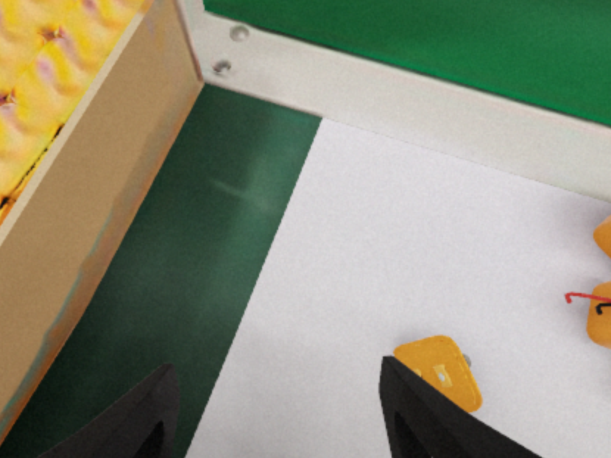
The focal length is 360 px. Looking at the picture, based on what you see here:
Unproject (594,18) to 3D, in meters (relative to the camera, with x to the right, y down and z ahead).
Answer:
(0.177, -0.128, 0.244)

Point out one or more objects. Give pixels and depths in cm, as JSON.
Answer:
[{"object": "open cardboard packing box", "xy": [0, 333], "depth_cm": 11.6}]

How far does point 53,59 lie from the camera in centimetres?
13.3

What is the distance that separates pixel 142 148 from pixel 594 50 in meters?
0.27

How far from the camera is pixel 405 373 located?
0.09 metres

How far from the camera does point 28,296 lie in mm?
122

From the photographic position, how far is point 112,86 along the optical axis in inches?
5.10

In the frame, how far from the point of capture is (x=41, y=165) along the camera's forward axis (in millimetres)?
114

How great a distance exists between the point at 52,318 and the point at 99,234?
0.04m

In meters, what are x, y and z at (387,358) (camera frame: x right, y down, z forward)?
(0.022, 0.036, 0.098)

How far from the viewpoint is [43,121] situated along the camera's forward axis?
0.12 metres

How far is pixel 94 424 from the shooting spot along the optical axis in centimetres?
6.6

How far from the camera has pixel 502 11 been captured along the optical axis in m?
0.24

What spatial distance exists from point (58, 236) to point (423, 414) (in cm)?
13.1

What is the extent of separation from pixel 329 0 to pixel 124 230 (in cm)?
18.8
